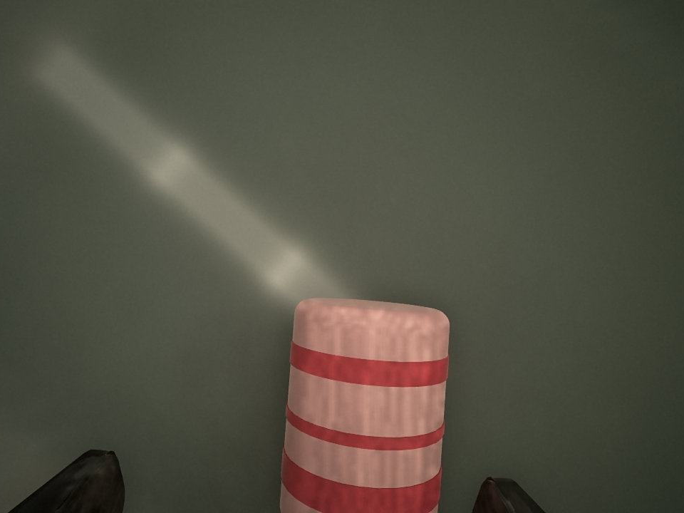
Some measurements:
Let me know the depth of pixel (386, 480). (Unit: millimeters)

78

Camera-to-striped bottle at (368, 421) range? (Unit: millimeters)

78

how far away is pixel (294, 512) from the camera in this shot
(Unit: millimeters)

83

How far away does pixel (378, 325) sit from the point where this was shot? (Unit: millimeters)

79

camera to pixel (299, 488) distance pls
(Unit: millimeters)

82

